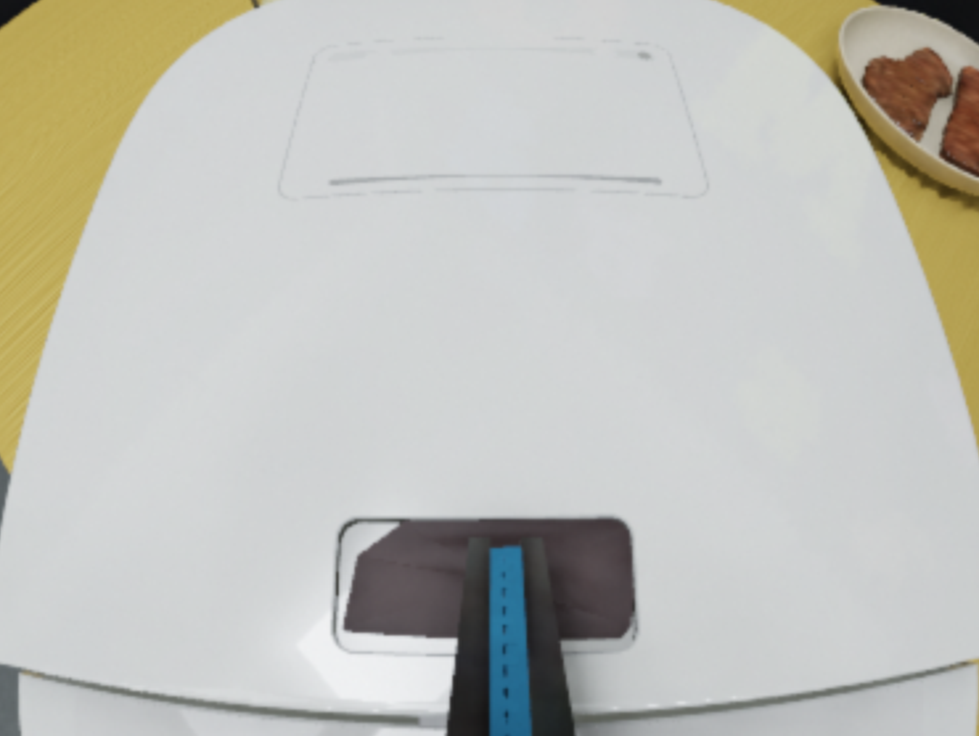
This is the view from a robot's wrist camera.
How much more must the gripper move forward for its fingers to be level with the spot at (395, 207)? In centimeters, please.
7.3 centimetres
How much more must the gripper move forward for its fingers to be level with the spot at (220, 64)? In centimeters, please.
13.3 centimetres
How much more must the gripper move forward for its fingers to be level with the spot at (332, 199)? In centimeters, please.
7.7 centimetres
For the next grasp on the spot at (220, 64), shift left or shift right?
left
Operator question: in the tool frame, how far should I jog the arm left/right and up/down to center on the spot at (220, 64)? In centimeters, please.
9.2 centimetres left; 9.1 centimetres up
